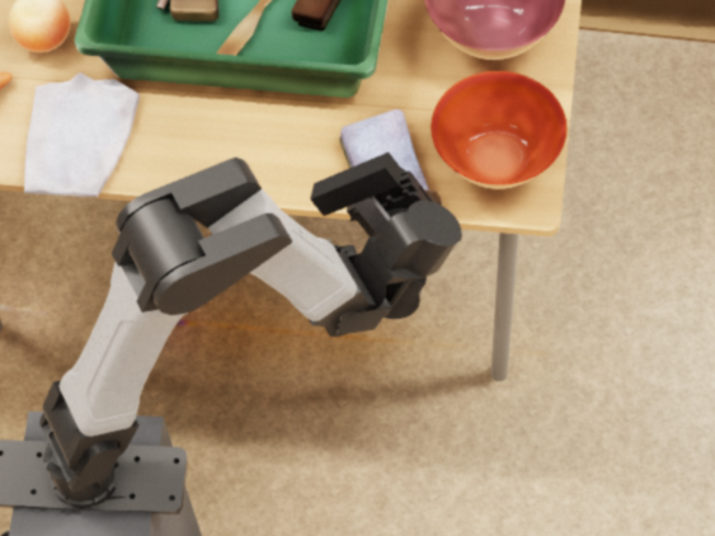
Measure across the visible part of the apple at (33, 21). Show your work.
Real span ≈ 7.1 cm
Edges: (7, 21), (70, 21)
Span in the image = 70 - 7 = 63 px
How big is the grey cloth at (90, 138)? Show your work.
Real span ≈ 11.2 cm
Edges: (29, 128), (125, 144)
Span in the image = √((125 - 29)² + (144 - 128)²) = 97 px
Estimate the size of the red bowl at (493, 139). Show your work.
Real span ≈ 13.5 cm
Edges: (454, 83), (542, 171)
Span in the image = √((542 - 454)² + (171 - 83)²) = 124 px
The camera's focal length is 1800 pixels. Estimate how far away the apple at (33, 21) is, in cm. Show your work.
Depth = focal length · real span / span in the image = 1800 · 7.1 / 63 = 202.9 cm
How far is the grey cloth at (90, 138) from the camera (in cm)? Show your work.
Depth = focal length · real span / span in the image = 1800 · 11.2 / 97 = 207.8 cm
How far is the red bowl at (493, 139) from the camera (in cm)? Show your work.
Depth = focal length · real span / span in the image = 1800 · 13.5 / 124 = 196.0 cm
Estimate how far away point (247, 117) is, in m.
2.009
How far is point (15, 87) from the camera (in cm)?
204.5
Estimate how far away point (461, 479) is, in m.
2.269
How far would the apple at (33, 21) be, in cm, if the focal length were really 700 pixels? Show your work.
Depth = focal length · real span / span in the image = 700 · 7.1 / 63 = 78.9 cm
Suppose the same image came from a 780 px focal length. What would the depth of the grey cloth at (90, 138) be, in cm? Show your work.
Depth = focal length · real span / span in the image = 780 · 11.2 / 97 = 90.1 cm
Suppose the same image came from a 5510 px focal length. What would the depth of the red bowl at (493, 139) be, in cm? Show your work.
Depth = focal length · real span / span in the image = 5510 · 13.5 / 124 = 599.9 cm
